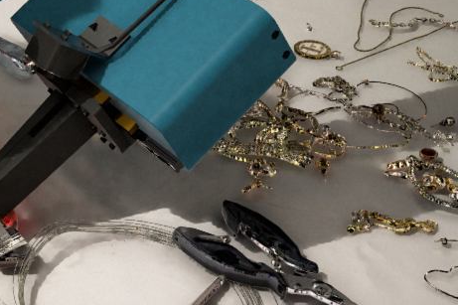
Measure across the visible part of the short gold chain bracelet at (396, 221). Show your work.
True size: about 4.9 cm
Endpoints: (351, 221), (437, 221)
Size in pixels = 437 - 351 = 86 px
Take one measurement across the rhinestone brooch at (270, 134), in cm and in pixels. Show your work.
True size: about 2.0 cm
Endpoints: (256, 136), (289, 133)
Size in pixels = sqrt((289 - 256)^2 + (136 - 133)^2) = 33 px
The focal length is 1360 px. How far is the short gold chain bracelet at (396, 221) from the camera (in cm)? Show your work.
Distance from the camera = focal length * true size / size in pixels = 1360 * 4.9 / 86 = 77.5 cm
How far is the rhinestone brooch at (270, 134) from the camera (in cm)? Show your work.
Distance from the camera = focal length * true size / size in pixels = 1360 * 2.0 / 33 = 82.4 cm
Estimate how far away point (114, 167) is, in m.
0.802
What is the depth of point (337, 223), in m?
0.762
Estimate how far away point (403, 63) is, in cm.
93.2
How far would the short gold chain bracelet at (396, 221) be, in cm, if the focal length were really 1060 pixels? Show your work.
Distance from the camera = focal length * true size / size in pixels = 1060 * 4.9 / 86 = 60.4 cm
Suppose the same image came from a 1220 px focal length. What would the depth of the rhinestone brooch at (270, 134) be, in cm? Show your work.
Distance from the camera = focal length * true size / size in pixels = 1220 * 2.0 / 33 = 73.9 cm
